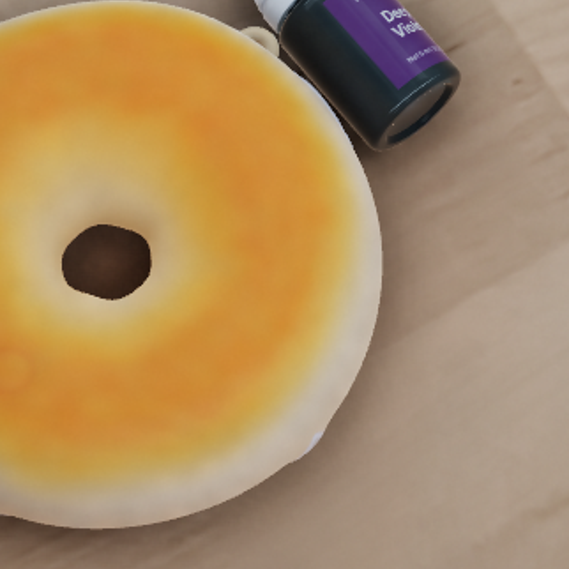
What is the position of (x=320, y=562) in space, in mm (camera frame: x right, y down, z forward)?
(6, 43, 641)

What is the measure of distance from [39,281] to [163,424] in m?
0.031

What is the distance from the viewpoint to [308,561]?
641 millimetres

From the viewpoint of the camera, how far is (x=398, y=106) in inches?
25.44

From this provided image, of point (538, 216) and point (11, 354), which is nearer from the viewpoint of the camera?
point (11, 354)

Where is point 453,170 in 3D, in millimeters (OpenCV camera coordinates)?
(27, -18, 662)

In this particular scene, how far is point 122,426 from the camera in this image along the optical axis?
0.613 m

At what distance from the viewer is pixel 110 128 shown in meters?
0.631

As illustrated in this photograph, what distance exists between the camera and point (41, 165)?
2.066ft

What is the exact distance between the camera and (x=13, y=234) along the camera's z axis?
628mm

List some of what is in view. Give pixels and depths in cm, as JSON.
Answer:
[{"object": "purple-labeled food color bottle", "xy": [361, 48], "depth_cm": 64.8}]

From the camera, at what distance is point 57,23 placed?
25.07 inches

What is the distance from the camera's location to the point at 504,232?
25.93 inches

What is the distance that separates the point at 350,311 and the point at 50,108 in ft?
0.182

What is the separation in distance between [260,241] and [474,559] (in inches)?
2.43

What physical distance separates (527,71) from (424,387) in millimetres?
56
